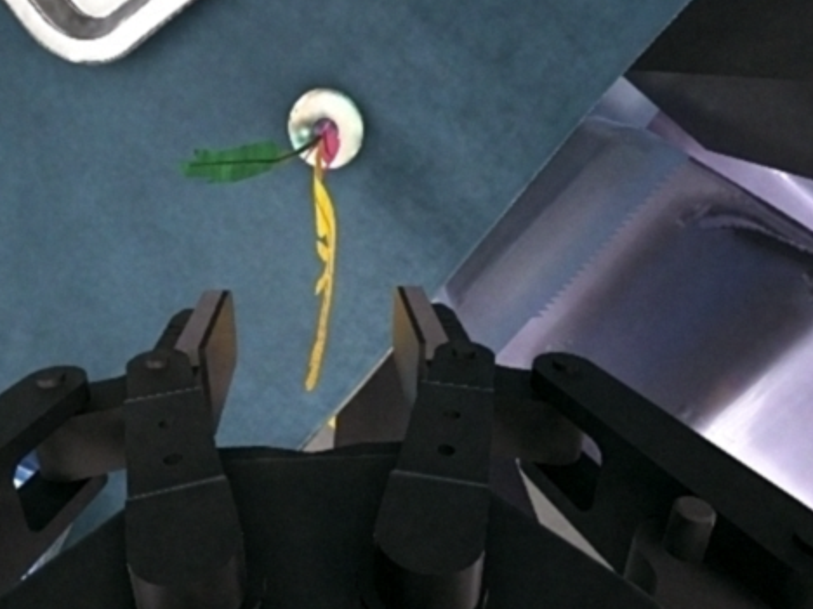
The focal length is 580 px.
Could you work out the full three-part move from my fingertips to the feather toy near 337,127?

12 millimeters right, 33 millimeters up, 173 millimeters forward.

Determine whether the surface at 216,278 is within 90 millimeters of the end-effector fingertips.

Nope.

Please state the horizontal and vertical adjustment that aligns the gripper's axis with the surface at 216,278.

61 millimeters left, 58 millimeters down.

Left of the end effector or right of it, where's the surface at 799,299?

Right.

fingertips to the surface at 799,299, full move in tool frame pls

285 millimeters right, 65 millimeters down, 166 millimeters forward.

